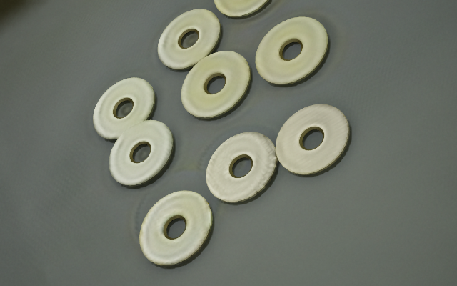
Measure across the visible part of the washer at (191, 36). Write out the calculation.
Actual size ≈ 3.1 cm
Edges: (160, 59), (217, 18)
Apparent size = sqrt((217 - 160)^2 + (59 - 18)^2) = 70 px
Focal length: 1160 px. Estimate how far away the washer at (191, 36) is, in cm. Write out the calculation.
Depth = focal length * actual size / apparent size = 1160 * 3.1 / 70 = 51.4 cm
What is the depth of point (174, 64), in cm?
50.0
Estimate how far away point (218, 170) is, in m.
0.459
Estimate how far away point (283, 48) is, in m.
0.476
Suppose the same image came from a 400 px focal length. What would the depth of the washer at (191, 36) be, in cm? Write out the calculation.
Depth = focal length * actual size / apparent size = 400 * 3.1 / 70 = 17.7 cm
